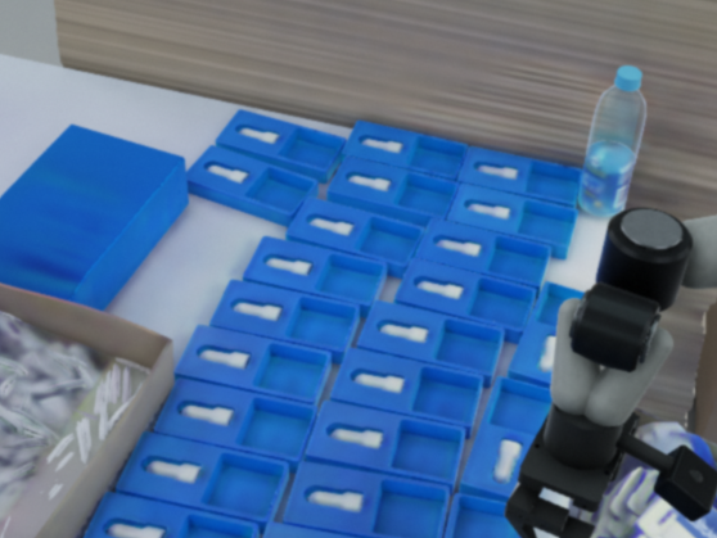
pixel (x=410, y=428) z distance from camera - 1.3 meters.
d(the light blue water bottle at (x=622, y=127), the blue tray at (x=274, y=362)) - 0.5 meters.
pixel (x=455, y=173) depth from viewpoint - 1.7 meters.
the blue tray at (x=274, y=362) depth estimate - 1.4 meters.
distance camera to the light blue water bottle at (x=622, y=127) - 1.5 meters.
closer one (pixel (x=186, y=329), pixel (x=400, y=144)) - Pixel (x=186, y=329).
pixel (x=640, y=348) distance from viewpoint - 0.9 meters.
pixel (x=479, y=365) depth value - 1.4 meters.
